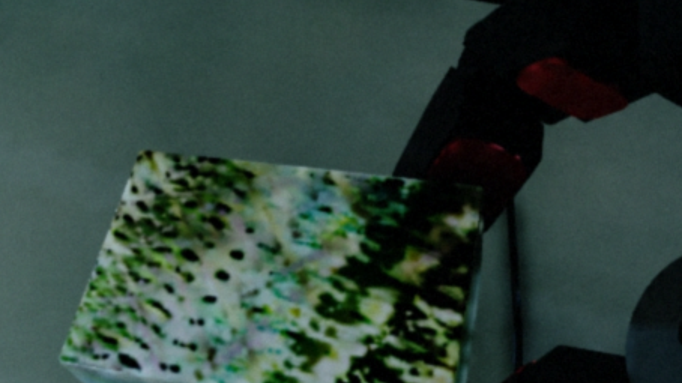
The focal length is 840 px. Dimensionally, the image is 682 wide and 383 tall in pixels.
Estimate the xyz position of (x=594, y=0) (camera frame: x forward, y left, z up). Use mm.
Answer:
(250, -75, 57)

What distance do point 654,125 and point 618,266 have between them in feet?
0.32

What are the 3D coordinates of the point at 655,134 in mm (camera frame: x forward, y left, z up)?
(469, -175, 32)

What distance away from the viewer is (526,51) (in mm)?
275

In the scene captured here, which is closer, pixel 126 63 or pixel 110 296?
pixel 110 296

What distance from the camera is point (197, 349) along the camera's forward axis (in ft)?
0.95

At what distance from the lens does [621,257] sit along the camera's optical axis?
0.43m

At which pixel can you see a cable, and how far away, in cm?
[514,296], 41.6 cm

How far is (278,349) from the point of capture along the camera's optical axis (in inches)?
11.21

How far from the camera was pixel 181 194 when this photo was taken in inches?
12.71

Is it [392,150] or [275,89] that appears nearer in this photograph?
[392,150]

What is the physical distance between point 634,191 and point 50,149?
34.0cm

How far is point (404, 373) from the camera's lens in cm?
27.4

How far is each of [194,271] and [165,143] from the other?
0.703 feet

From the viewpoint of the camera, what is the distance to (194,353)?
0.29 metres

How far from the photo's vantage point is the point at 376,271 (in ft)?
0.97

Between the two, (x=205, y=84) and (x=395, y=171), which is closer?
(x=395, y=171)

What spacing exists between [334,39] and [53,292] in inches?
9.08
